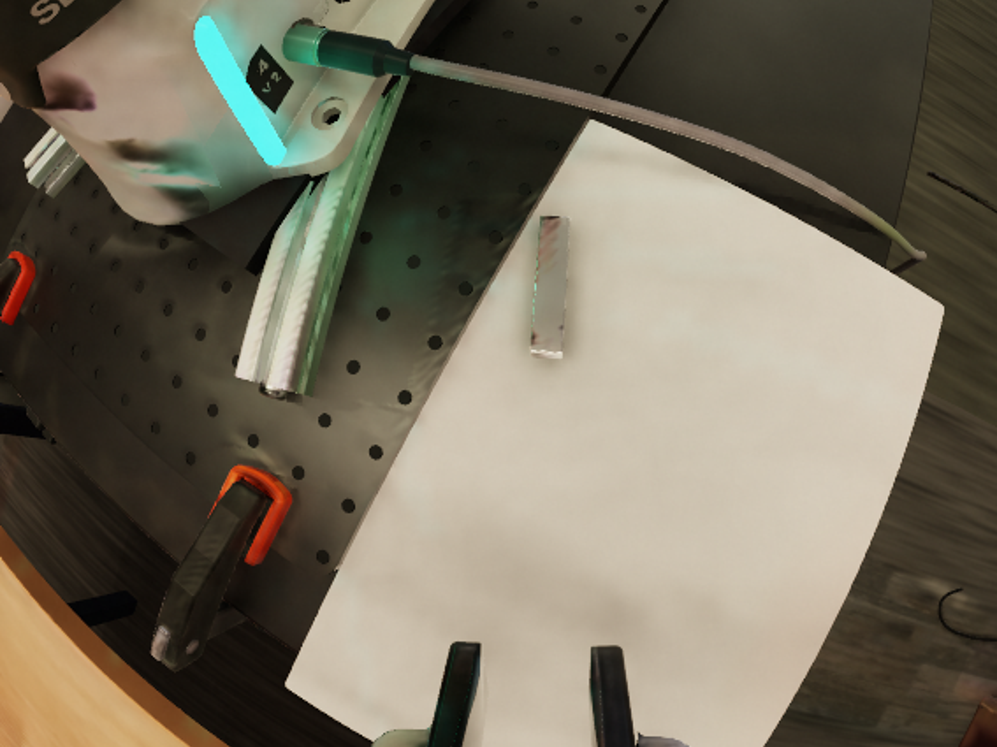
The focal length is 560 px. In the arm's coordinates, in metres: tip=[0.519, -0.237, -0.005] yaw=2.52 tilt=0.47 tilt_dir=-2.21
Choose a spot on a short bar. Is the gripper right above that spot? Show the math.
Short bar: at (547, 324)
Where the gripper would land: (545, 587)
Offset right in the picture ≈ 0.001 m
Offset up in the picture ≈ 0.104 m
Picture right, in the arm's axes = (cos(yaw), sin(yaw)) = (cos(2.52), sin(2.52)) = (-0.813, 0.582)
Picture up, in the arm's axes = (-sin(yaw), cos(yaw)) = (-0.582, -0.813)
Move = offset right × picture right + offset up × picture up = 0.001 × (-0.813, 0.582) + 0.104 × (-0.582, -0.813) = (-0.061, -0.084) m
New position = tip + move = (0.519, -0.237) + (-0.061, -0.084) = (0.458, -0.321) m
Distance to move = √((-0.061)² + (-0.084)²) = 0.104 m
Lined up (within 0.02 m)? 0.104 ≥ 0.02, so no
